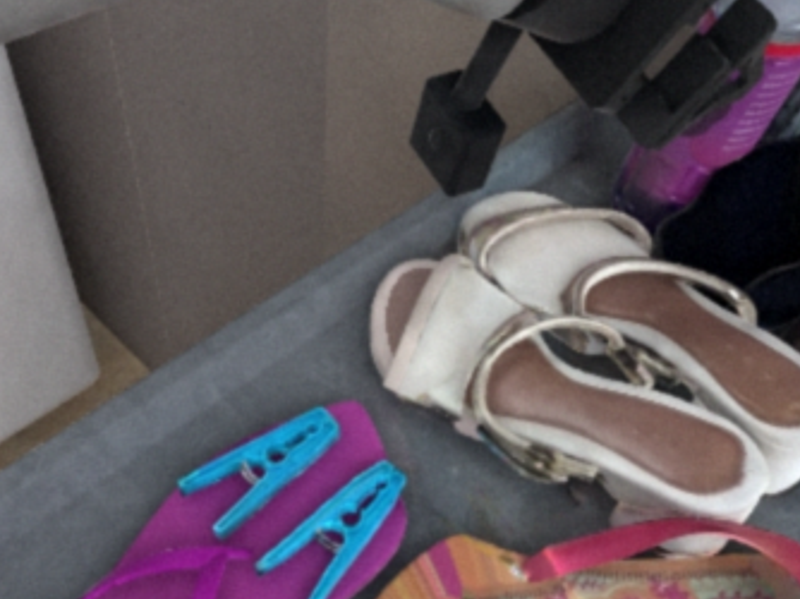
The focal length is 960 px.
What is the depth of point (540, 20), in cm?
38.1
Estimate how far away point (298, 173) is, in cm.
100.1
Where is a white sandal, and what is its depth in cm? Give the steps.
Pixel: (441, 374)
Opposite edges: (378, 288), (752, 510)
Size in the image = √((752 − 378)² + (510 − 288)²) = 435 px
Actual size ≈ 23.1 cm
Distance from the camera = focal length × actual size ÷ size in the image = 960 × 23.1 ÷ 435 = 51.0 cm
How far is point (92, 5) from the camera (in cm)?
28.7
